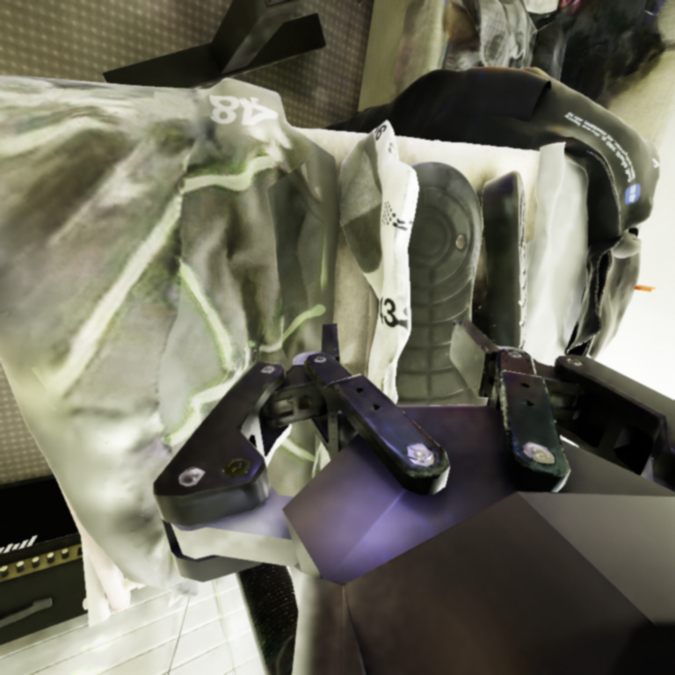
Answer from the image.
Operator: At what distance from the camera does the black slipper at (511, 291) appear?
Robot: 30 cm
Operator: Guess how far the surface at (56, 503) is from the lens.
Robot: 103 cm
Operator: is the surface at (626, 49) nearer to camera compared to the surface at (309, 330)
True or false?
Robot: false
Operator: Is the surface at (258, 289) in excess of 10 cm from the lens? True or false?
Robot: true
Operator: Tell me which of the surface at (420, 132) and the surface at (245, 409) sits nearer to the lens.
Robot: the surface at (245, 409)
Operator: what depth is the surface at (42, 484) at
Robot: 109 cm
